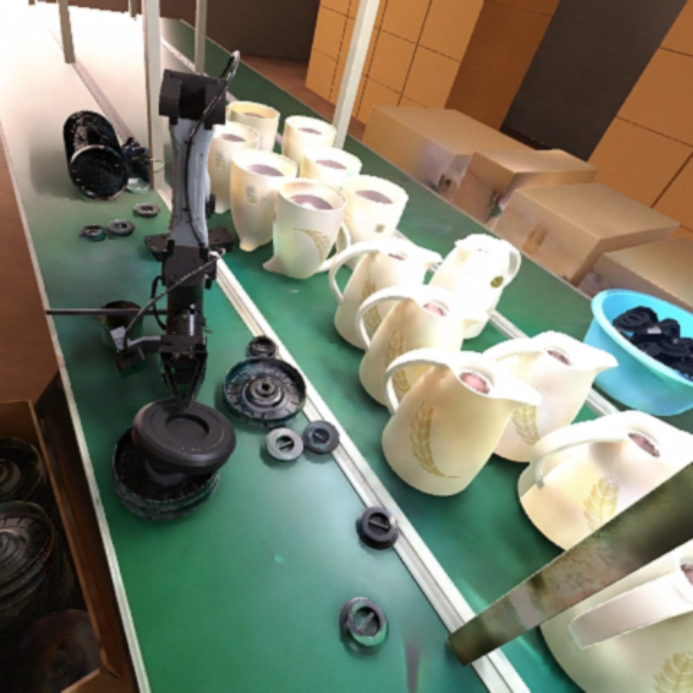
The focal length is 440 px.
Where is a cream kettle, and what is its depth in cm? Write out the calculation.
Pixel: (446, 436)
Endpoints: (391, 466), (489, 357)
Size in pixels = √((489 − 391)² + (466 − 357)²) = 147 px
True size ≈ 21.6 cm
Depth = focal length × true size / size in pixels = 440 × 21.6 / 147 = 64.7 cm
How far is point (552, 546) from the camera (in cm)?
64.5
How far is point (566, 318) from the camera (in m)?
1.119
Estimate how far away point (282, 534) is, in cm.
57.9
